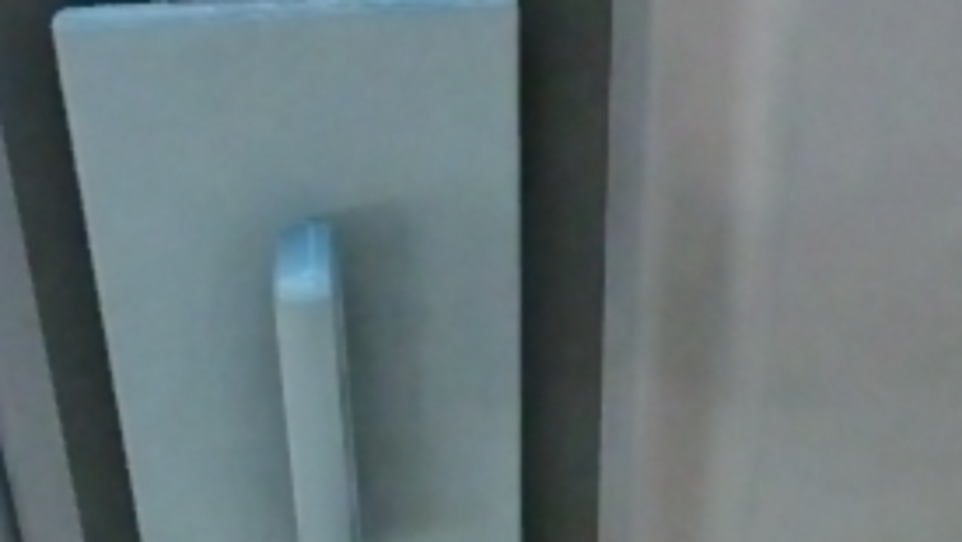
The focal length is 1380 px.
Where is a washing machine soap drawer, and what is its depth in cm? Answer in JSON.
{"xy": [344, 138], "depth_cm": 15.3}
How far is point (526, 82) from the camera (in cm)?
15.5
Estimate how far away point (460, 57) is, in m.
0.149
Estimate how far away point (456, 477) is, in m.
0.175
